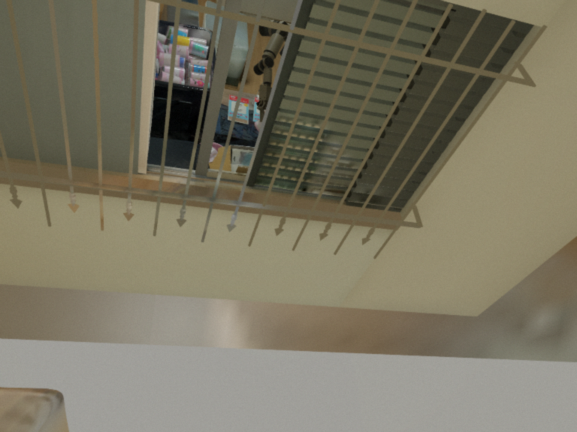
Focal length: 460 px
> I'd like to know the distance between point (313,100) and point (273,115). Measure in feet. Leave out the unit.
0.6
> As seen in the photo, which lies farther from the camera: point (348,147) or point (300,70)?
point (348,147)
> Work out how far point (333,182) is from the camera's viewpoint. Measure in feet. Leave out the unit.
7.5
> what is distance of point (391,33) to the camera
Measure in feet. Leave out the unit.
5.5
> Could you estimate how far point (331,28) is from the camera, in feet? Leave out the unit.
5.4
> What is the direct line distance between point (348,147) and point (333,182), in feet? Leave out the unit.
0.7
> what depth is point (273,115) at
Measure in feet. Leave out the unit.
6.3
